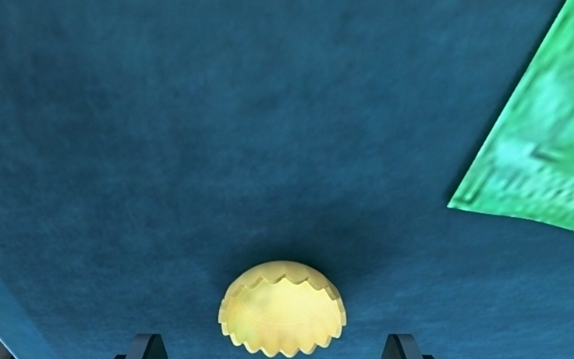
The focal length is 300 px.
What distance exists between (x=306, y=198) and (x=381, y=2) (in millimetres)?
65

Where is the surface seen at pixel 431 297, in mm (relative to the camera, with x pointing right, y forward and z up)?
(65, 141, -53)

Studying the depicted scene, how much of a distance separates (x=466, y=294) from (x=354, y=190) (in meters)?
0.081

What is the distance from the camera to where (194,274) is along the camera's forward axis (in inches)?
5.09

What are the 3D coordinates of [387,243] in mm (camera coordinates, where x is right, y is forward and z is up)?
(40, 122, -25)

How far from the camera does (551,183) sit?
0.103 m

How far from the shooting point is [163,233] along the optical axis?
116 millimetres

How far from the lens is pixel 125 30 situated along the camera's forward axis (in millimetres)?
77

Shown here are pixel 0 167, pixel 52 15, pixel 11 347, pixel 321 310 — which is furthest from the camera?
pixel 11 347

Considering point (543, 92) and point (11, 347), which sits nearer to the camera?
point (543, 92)

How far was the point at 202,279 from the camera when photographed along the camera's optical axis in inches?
5.17

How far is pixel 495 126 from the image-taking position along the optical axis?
9.2 cm

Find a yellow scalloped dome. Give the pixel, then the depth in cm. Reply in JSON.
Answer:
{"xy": [302, 308], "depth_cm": 13.2}

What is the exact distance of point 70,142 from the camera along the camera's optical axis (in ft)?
0.309

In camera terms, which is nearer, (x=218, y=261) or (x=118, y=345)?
(x=218, y=261)

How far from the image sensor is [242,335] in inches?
4.92

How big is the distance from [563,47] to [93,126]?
0.137 m

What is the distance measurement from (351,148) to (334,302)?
62 mm
